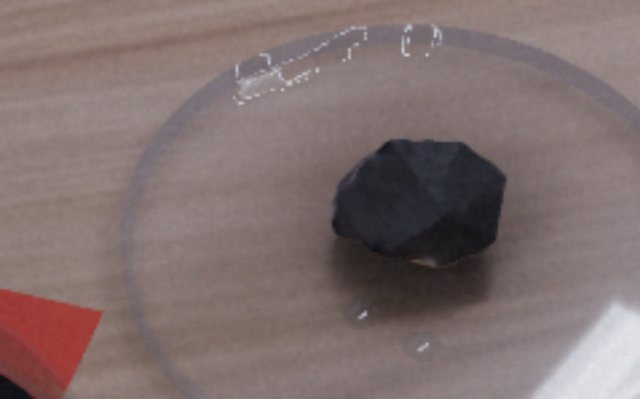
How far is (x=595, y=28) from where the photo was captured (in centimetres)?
29.2

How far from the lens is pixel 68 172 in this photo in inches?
10.58

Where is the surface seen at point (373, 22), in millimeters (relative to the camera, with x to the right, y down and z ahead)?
(10, -32, 294)

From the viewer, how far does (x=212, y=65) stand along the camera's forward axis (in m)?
0.286

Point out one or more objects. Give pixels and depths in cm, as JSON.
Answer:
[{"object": "grey mineral", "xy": [461, 191], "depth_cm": 24.4}]

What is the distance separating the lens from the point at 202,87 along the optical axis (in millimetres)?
282

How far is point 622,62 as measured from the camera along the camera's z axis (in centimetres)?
28.6

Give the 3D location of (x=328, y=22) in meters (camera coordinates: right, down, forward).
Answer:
(0.001, -0.032, 0.294)

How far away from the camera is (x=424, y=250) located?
9.60 inches

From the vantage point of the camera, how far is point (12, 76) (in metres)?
0.284

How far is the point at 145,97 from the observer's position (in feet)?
0.921
